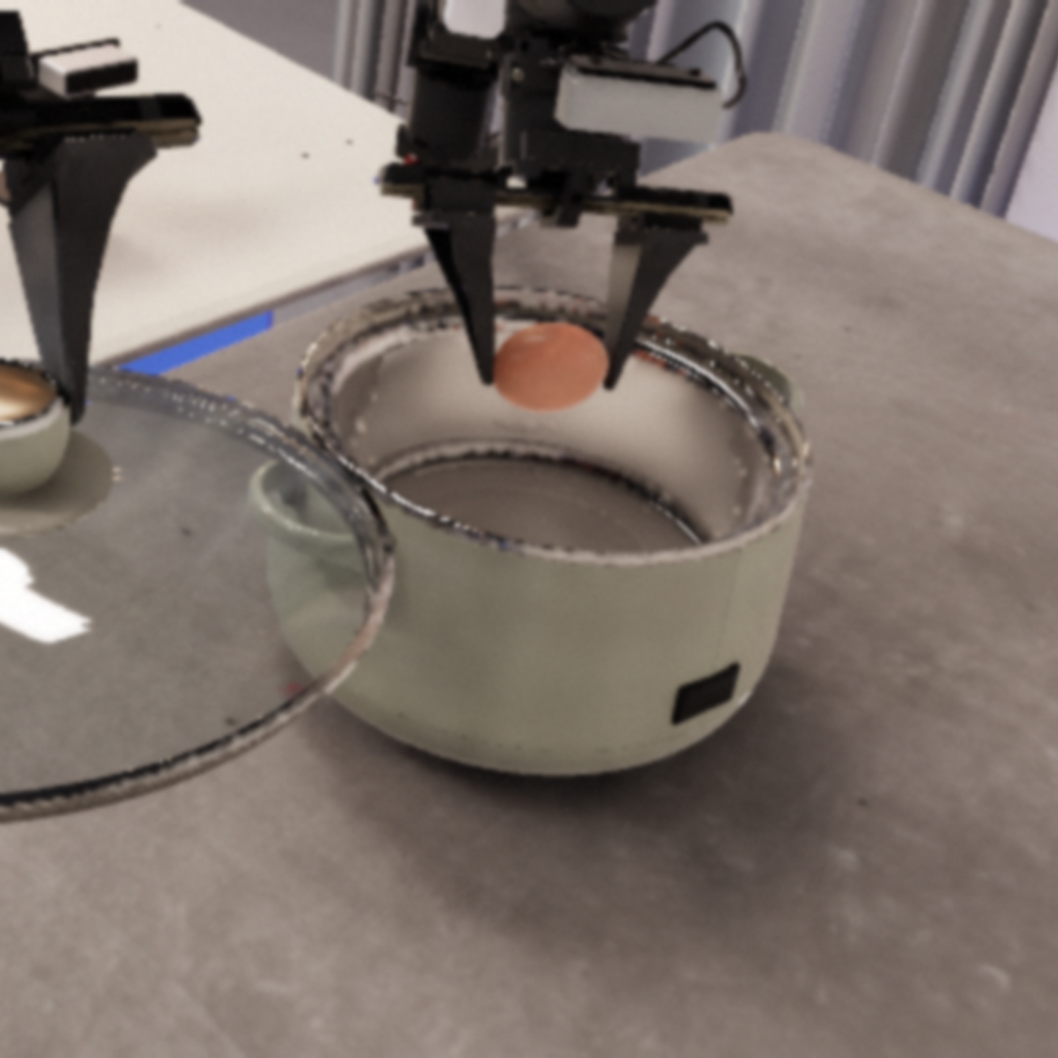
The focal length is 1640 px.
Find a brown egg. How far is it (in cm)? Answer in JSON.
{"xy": [557, 354], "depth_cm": 74.3}
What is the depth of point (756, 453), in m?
0.785
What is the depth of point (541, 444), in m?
0.875
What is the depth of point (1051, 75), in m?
2.052
